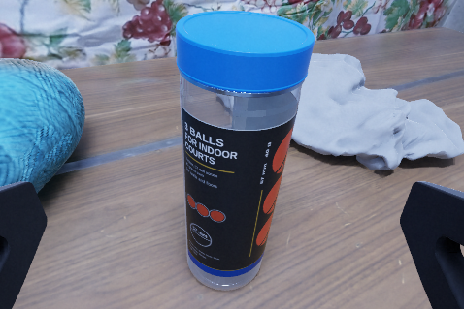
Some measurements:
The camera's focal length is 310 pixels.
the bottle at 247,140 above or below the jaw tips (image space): above
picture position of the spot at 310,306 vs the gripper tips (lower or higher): lower
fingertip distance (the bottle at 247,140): 6 cm
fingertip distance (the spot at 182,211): 22 cm
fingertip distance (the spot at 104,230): 22 cm
